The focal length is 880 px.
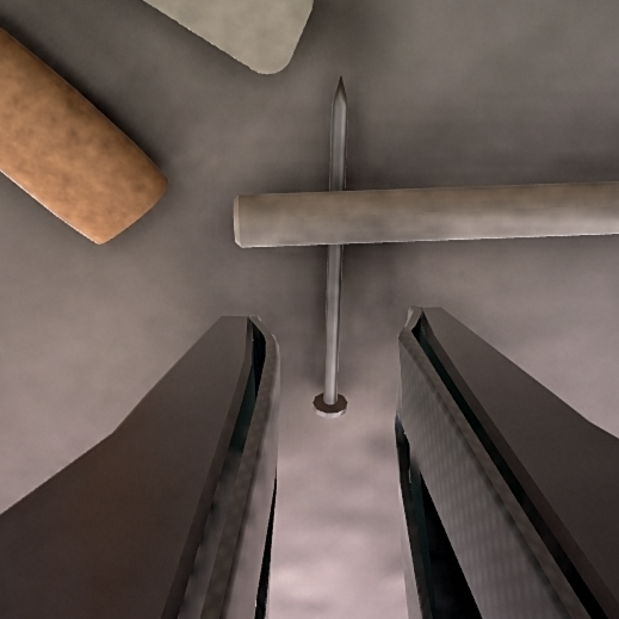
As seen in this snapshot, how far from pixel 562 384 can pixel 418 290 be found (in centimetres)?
2.3

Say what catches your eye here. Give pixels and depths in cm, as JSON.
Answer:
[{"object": "thin wooden stick", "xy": [425, 222], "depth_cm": 8.5}, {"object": "nail", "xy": [334, 271], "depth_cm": 9.4}]

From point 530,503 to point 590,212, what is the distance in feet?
0.14

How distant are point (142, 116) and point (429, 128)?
2.8 centimetres

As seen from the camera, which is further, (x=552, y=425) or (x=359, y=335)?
(x=359, y=335)

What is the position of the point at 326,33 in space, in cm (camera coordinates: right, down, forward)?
(0.2, -2.6, 8.3)

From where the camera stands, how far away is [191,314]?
100mm

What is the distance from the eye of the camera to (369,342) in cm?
10.3

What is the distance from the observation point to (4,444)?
11.1cm

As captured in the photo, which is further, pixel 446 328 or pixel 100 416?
pixel 100 416

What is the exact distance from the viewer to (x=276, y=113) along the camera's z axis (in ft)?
0.28

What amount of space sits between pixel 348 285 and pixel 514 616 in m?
0.06

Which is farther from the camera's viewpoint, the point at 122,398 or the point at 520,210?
the point at 122,398

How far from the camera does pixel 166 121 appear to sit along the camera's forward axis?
0.09 metres

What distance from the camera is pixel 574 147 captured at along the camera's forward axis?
89 millimetres

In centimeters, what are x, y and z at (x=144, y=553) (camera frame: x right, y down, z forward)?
(-0.9, 1.3, 4.5)

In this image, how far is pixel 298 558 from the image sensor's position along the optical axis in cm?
12.5

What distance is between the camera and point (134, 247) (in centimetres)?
9.5
